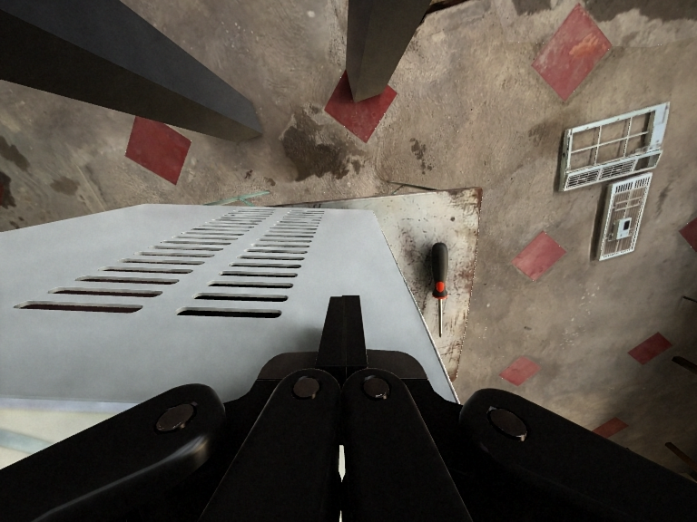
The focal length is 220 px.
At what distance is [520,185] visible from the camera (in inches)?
44.87

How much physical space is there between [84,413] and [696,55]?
205.4 cm

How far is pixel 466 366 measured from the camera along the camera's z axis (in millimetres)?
1624

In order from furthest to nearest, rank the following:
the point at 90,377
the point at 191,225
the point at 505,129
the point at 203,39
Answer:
the point at 505,129, the point at 203,39, the point at 191,225, the point at 90,377

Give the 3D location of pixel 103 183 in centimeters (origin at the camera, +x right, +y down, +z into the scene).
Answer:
(-119.7, -38.0, 106.7)

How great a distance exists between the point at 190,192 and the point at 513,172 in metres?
1.64

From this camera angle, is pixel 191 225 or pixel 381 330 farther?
pixel 191 225

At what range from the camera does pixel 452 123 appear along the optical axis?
3.338 feet

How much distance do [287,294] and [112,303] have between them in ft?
0.27

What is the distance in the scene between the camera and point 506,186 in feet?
3.74

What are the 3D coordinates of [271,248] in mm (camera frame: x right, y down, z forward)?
(-62, -10, 178)

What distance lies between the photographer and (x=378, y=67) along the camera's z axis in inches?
26.52

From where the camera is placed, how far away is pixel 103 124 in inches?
38.34

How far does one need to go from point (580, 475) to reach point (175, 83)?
0.73 meters

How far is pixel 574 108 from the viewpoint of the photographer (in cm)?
100.8

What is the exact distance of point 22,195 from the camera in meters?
1.07

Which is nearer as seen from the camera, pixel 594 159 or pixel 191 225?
pixel 191 225
